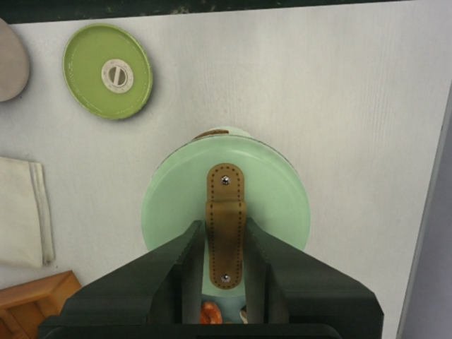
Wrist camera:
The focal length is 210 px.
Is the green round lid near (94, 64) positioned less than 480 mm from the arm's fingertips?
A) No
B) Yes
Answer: B
